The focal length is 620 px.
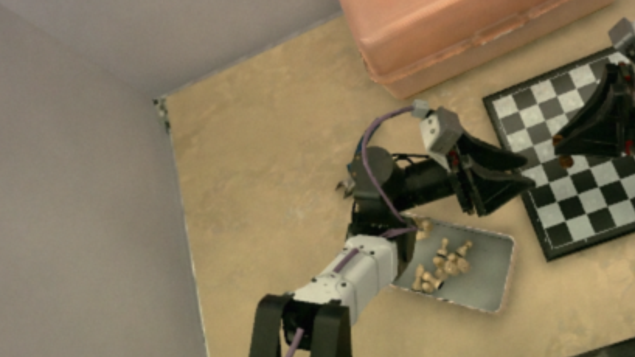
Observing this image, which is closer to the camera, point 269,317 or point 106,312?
point 269,317

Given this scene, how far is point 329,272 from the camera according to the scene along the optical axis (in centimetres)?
66.8

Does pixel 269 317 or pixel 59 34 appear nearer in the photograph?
pixel 269 317

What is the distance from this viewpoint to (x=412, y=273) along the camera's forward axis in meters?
0.983

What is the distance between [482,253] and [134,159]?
0.647 metres

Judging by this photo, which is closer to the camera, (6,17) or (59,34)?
(6,17)

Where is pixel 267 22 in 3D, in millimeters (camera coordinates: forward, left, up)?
(1178, 94, 298)

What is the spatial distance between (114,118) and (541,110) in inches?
29.51

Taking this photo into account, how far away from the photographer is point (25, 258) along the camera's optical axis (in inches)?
33.18

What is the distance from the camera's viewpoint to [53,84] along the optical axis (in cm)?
102.8

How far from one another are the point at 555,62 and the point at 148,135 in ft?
2.532

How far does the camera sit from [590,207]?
2.921 ft

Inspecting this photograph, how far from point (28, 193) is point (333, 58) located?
1.842ft

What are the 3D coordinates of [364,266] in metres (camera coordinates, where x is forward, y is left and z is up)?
(0.697, -0.053, -0.098)

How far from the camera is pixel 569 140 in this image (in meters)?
0.754

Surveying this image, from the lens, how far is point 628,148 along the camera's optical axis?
28.84 inches

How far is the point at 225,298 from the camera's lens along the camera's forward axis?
110.5 cm
